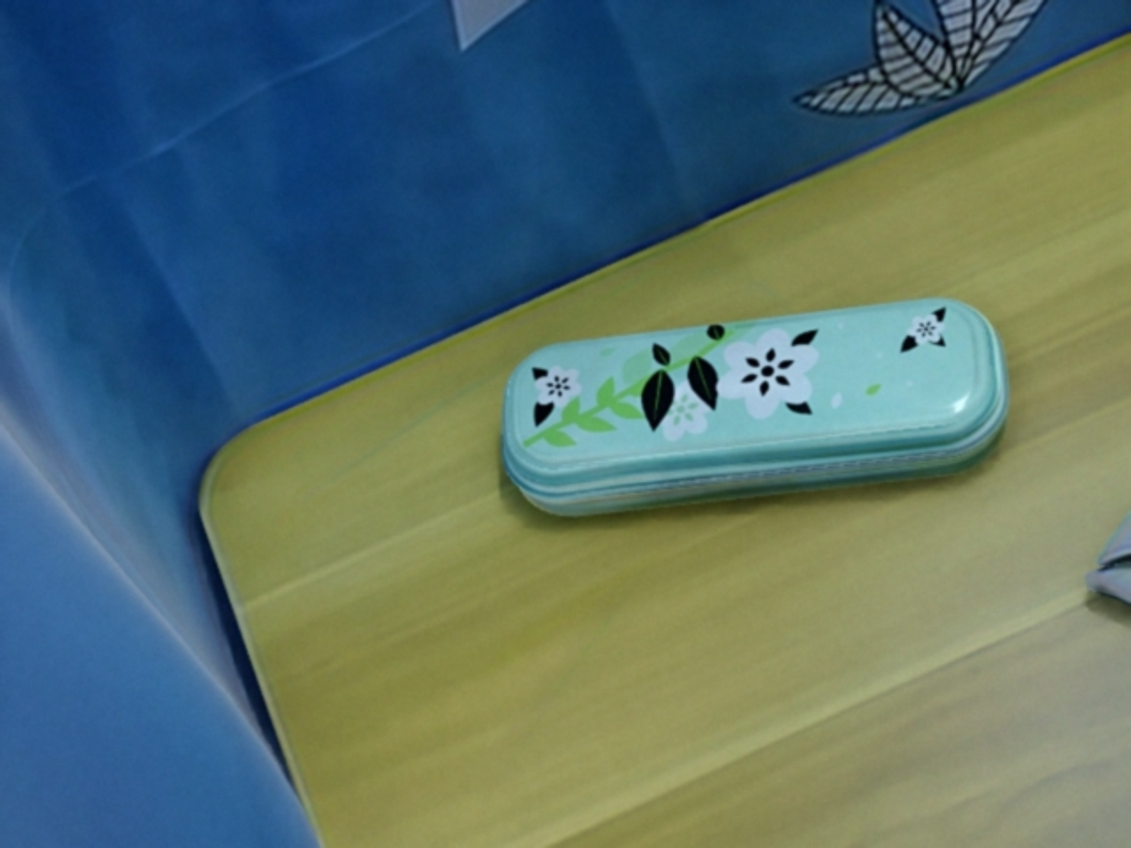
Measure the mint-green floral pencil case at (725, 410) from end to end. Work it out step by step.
True span ≈ 22.3 cm
Edge pixels: (502, 435), (1008, 379)
Apparent span = √((1008 - 502)² + (435 - 379)²) = 509 px
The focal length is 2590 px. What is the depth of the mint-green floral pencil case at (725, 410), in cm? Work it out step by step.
Depth = focal length × true span / apparent span = 2590 × 22.3 / 509 = 113.5 cm
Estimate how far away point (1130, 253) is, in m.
1.175
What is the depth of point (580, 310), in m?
1.225
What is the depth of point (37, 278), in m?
1.065
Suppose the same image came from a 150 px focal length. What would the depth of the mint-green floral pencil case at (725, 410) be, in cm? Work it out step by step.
Depth = focal length × true span / apparent span = 150 × 22.3 / 509 = 6.6 cm
